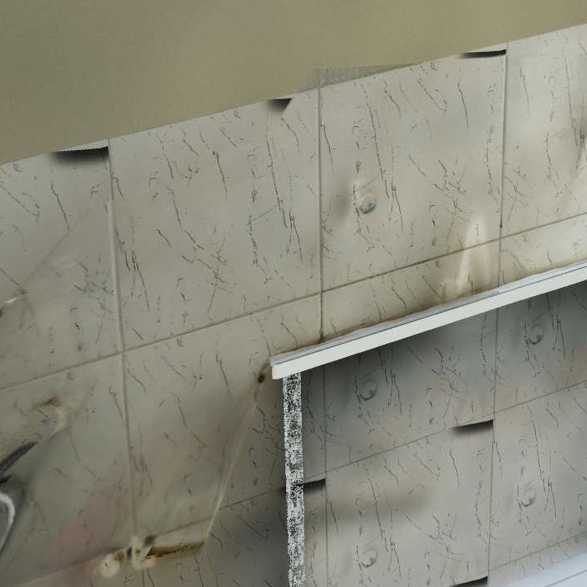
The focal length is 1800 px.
The camera depth at the surface at (299, 448) is 415 cm.
In this image, the depth of the surface at (298, 549) is roughly 428 cm.
The camera sees the surface at (292, 459) at a depth of 415 cm.
Looking through the camera, the surface at (299, 502) is about 422 cm away.
